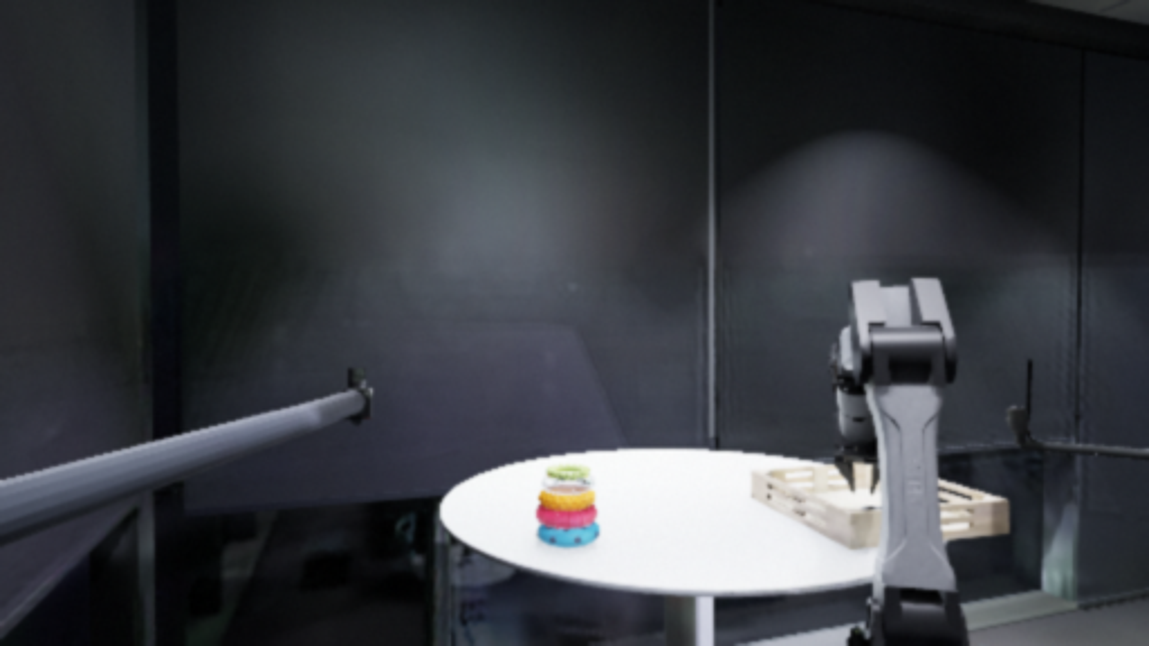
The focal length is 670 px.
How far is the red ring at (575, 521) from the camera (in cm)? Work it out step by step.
True size ≈ 9.0 cm
Edge pixels: (536, 517), (596, 517)
Apparent size = 596 - 536 = 60 px
Distance = focal length * true size / apparent size = 670 * 9.0 / 60 = 100.5 cm
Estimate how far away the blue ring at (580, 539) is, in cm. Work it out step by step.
True size ≈ 9.0 cm
Edge pixels: (538, 537), (598, 535)
Apparent size = sqrt((598 - 538)^2 + (537 - 535)^2) = 60 px
Distance = focal length * true size / apparent size = 670 * 9.0 / 60 = 100.5 cm
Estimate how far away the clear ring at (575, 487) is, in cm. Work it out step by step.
True size ≈ 8.0 cm
Edge pixels: (541, 485), (594, 485)
Apparent size = 594 - 541 = 53 px
Distance = focal length * true size / apparent size = 670 * 8.0 / 53 = 101.1 cm
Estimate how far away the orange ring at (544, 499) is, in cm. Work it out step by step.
True size ≈ 8.5 cm
Edge pixels: (538, 502), (594, 499)
Apparent size = sqrt((594 - 538)^2 + (502 - 499)^2) = 56 px
Distance = focal length * true size / apparent size = 670 * 8.5 / 56 = 101.7 cm
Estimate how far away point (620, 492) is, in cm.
131.4
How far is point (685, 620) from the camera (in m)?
1.261
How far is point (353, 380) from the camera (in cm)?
66.2
